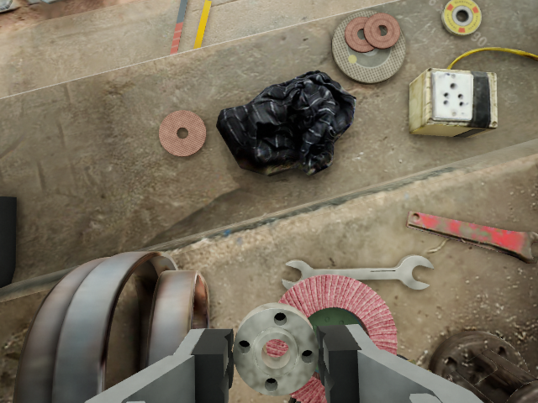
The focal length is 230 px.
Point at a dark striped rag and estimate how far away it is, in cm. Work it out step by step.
Position in the image: (301, 139)
Endpoints: (235, 158), (356, 97)
Span in the image = sqrt((356 - 235)^2 + (158 - 97)^2) = 136 px
Physical span: about 16.1 cm
Depth = focal length * physical span / span in the image = 230 * 16.1 / 136 = 27.2 cm
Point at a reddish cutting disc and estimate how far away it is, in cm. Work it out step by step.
Position in the image: (197, 133)
Endpoints: (161, 143), (204, 122)
Span in the image = sqrt((204 - 161)^2 + (143 - 122)^2) = 48 px
Physical span: about 6.4 cm
Depth = focal length * physical span / span in the image = 230 * 6.4 / 48 = 30.7 cm
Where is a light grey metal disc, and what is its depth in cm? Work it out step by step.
Position in the image: (253, 333)
Endpoints: (233, 349), (318, 349)
Span in the image = 318 - 233 = 85 px
Physical span: about 3.0 cm
Depth = focal length * physical span / span in the image = 230 * 3.0 / 85 = 8.1 cm
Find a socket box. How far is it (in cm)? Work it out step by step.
Position in the image: (434, 110)
Endpoints: (452, 136), (454, 69)
Span in the image = sqrt((454 - 452)^2 + (136 - 69)^2) = 67 px
Physical span: about 8.2 cm
Depth = focal length * physical span / span in the image = 230 * 8.2 / 67 = 28.1 cm
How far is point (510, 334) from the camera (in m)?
0.26
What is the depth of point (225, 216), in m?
0.30
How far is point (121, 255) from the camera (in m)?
0.17
